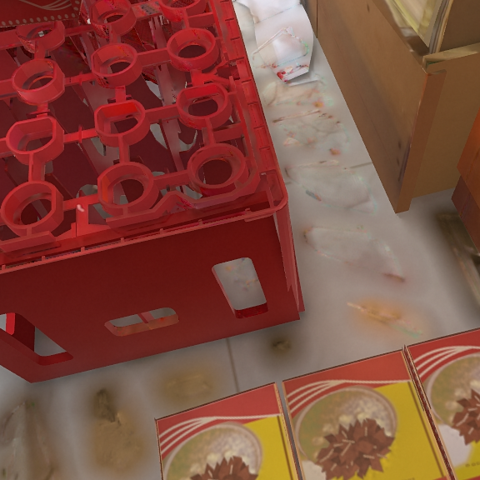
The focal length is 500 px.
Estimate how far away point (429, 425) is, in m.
0.383
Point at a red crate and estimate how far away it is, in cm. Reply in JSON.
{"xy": [148, 244], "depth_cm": 35.7}
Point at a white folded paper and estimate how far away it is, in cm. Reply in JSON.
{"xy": [286, 39], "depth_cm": 72.6}
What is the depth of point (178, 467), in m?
0.385
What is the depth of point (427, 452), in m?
0.374
